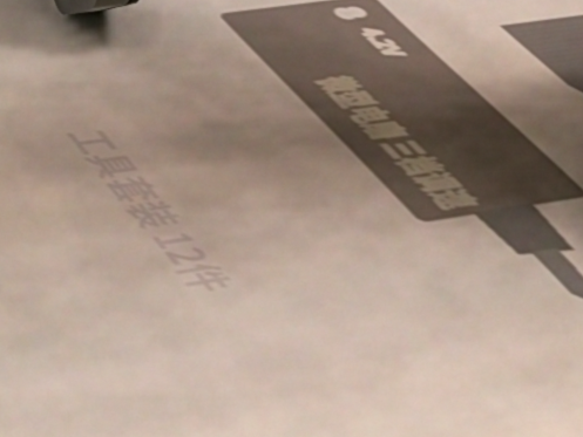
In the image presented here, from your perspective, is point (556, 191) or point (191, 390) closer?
point (191, 390)

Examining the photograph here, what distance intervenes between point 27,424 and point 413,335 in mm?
51

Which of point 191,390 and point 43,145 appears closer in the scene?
point 191,390

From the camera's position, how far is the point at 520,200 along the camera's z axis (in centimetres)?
43.5

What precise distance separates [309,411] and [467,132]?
3.05 inches

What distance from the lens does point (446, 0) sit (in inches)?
19.38

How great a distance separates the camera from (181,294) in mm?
408

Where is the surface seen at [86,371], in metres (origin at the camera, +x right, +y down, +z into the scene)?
(-0.024, 0.018, 0.390)

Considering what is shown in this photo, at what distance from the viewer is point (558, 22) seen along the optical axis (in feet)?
1.599

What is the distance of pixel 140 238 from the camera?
0.420 meters

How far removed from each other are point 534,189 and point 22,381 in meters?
0.084

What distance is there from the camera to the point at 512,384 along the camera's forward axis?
0.394m

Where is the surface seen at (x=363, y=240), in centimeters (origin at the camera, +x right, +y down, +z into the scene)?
(0.9, 0.3, 42.3)

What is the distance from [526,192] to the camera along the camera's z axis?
43.7 cm

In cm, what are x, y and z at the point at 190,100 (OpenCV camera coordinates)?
(-1.4, -1.6, 45.7)

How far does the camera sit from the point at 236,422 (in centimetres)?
38.3

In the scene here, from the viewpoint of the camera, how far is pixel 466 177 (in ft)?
1.443

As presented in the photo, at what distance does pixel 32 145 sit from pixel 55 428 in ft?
0.234

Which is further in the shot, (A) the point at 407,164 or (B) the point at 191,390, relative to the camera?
(A) the point at 407,164

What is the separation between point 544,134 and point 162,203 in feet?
0.187

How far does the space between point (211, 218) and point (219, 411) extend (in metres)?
0.047
